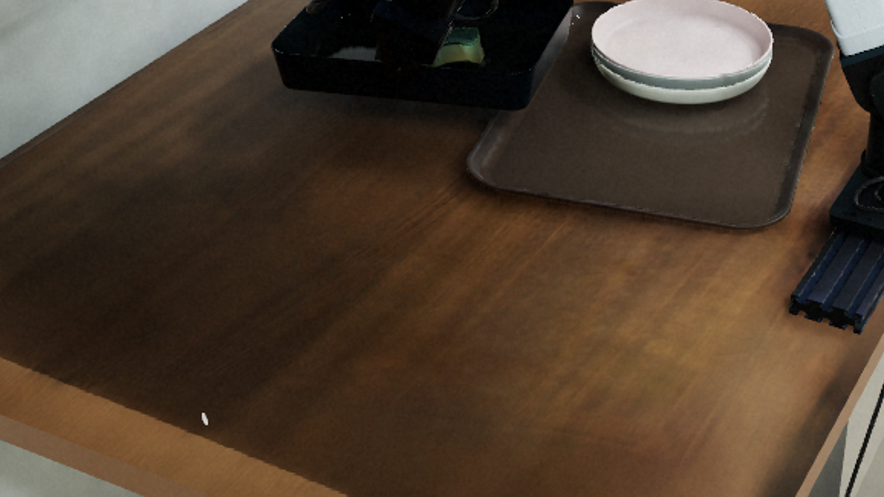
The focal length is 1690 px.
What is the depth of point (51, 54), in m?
1.619
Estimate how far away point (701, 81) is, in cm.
164.9
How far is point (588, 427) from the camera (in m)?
1.247
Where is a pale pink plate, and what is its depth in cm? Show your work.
Location: (664, 37)
Endpoints: (591, 36), (771, 36)
Size in the image = 771 - 591 = 180 px
Real size ~ 18.5 cm
Distance = focal length * real size / size in the image = 1690 * 18.5 / 180 = 173.7 cm
